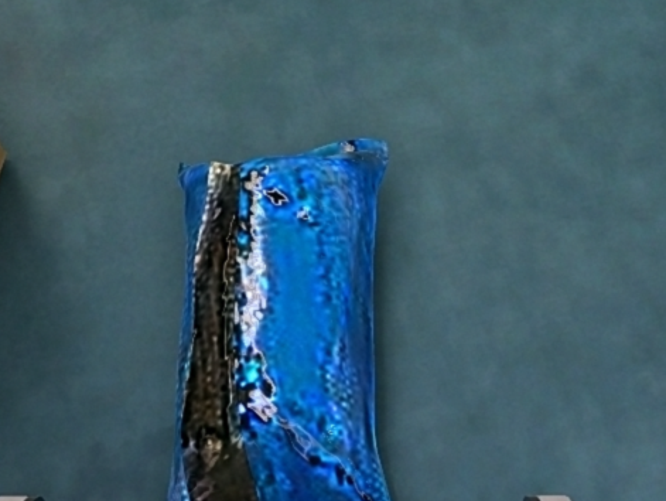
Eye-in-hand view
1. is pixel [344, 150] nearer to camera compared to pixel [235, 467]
nope
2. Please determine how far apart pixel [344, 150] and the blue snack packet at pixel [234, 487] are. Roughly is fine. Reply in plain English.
Approximately 10 cm.
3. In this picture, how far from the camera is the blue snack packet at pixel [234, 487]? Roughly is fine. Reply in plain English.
Looks like 18 cm.
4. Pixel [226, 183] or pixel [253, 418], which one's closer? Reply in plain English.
The nearer one is pixel [253, 418].
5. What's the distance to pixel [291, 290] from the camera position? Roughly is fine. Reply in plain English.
That's 19 cm.
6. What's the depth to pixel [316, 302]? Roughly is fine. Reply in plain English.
It's about 19 cm away.
